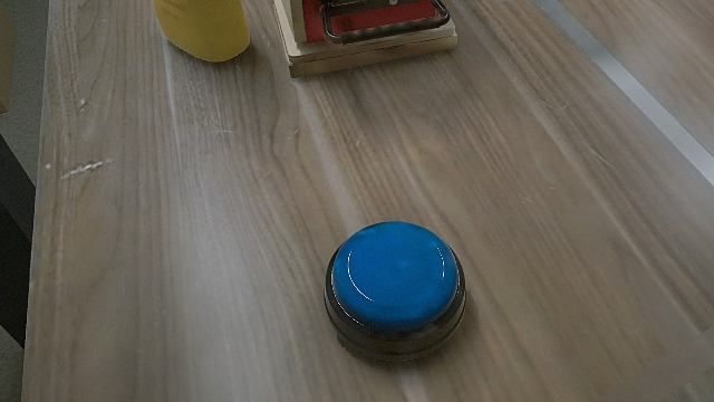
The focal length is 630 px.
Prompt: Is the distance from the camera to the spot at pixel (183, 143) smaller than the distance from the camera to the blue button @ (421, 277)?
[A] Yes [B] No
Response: B

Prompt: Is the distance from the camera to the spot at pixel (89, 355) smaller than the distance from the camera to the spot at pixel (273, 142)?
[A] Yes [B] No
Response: A

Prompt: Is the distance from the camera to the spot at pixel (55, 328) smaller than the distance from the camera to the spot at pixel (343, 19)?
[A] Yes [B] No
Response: A

